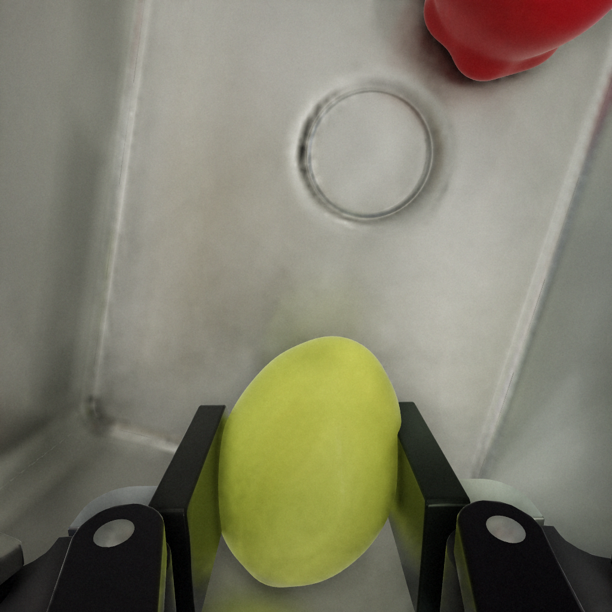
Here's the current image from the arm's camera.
* **camera range to the yellow green lemon near (x=293, y=433):** 0.079 metres
* **depth to point (x=187, y=218):** 0.133 metres
* **which farther point (x=557, y=603) or point (x=12, y=460):** point (x=12, y=460)
